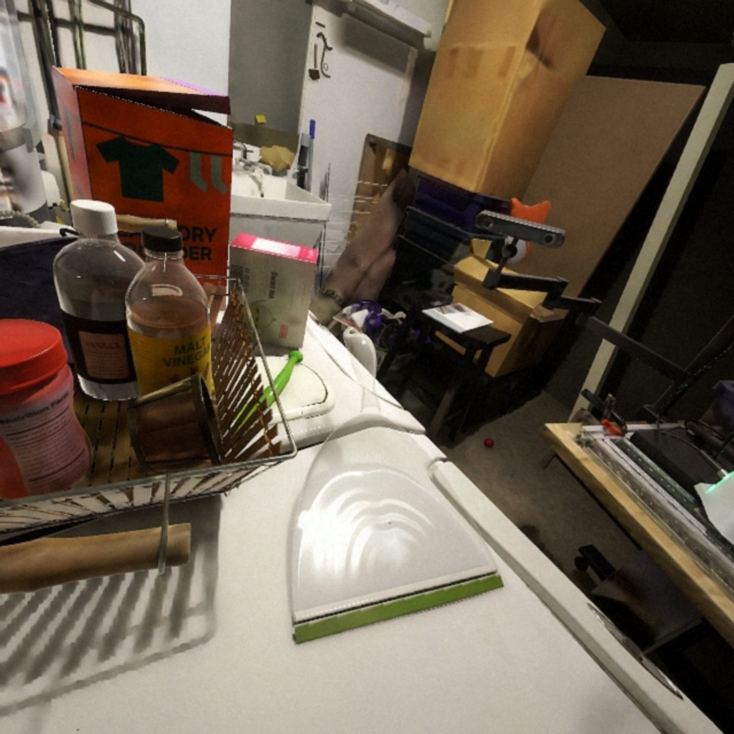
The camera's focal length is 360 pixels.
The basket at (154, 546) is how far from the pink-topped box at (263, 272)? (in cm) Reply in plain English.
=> 39.9 cm or so.
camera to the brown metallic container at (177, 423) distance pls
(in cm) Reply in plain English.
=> That's 27.5 cm.
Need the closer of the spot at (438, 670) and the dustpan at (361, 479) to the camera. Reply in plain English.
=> The spot at (438, 670) sits closer.
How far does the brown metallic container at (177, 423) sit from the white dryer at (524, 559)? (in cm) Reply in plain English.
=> About 38.7 cm.
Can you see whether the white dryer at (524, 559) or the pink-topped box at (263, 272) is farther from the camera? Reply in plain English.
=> My answer is the pink-topped box.
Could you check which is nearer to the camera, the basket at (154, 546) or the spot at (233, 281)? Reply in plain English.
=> Closer: the basket at (154, 546)
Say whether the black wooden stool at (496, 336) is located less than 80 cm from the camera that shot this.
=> no
